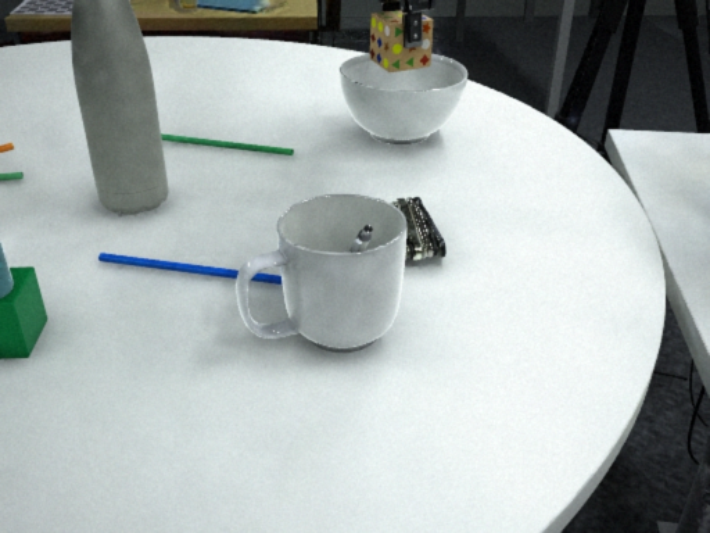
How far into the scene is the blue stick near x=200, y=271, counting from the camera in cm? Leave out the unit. 63.6
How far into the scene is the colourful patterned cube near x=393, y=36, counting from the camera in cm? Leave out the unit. 81.4
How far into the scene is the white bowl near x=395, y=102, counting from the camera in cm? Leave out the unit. 81.8
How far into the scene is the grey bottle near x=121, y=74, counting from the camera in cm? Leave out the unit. 65.5
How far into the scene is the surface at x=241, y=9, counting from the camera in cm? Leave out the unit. 143.9
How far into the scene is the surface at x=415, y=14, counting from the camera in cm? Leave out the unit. 79.7
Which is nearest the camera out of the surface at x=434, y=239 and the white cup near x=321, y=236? white cup near x=321, y=236
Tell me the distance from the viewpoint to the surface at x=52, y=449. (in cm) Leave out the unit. 46.7
